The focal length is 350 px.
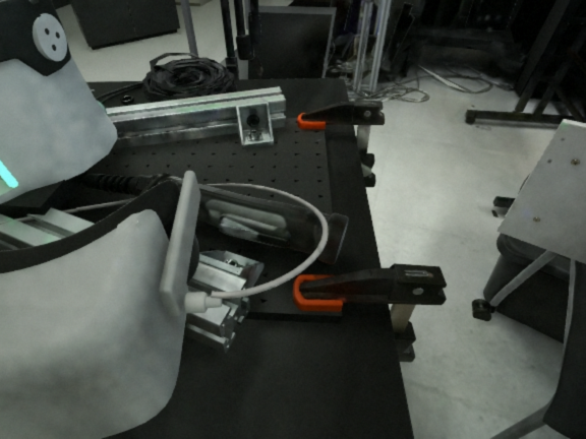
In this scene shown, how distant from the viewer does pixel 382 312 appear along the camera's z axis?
0.930ft

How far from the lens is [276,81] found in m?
0.588

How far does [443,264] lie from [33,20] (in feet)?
4.229

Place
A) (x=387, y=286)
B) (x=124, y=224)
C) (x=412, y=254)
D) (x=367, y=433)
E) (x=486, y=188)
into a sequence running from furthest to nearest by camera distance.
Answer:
(x=486, y=188) → (x=412, y=254) → (x=387, y=286) → (x=367, y=433) → (x=124, y=224)

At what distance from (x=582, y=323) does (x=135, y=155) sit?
74.0 centimetres

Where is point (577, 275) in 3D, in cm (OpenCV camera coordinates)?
(52.4, 10.5, 70.5)

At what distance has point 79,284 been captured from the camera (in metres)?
0.131

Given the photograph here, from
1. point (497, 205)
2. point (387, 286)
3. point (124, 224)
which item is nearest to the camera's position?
point (124, 224)

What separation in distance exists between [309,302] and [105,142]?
0.255 m

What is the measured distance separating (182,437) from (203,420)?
16 millimetres

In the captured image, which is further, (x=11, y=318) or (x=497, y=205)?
(x=497, y=205)

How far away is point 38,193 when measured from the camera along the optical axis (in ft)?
0.939

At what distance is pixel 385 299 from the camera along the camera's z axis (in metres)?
0.268

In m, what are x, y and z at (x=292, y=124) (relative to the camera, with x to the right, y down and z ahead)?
(-0.002, -0.127, 0.465)

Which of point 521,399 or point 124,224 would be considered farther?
point 521,399

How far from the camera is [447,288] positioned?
47.33 inches

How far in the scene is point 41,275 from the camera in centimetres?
13.3

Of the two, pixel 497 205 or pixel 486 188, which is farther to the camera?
pixel 486 188

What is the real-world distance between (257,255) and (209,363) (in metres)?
0.098

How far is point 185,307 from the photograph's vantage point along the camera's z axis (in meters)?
0.165

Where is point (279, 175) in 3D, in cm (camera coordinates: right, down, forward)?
(-1.7, -4.9, 38.7)

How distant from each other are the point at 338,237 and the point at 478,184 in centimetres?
153.9

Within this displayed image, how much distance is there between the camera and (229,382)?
0.785 ft
